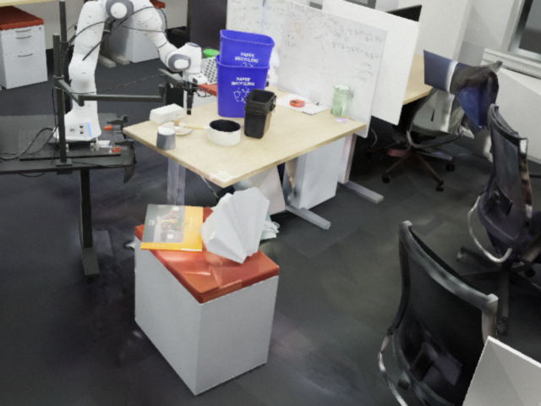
Prompt: Could you tell me the width of the blue recycling bin at pixel (x=255, y=49)?
Response: 0.3 metres

Prompt: What's the depth of the orange food box at pixel (x=167, y=233) in this frame?
Response: 2.8 metres

Prompt: The white pot at pixel (x=219, y=136) or the white marble-patterned sheet at pixel (x=313, y=107), which one's closer?
Response: The white pot

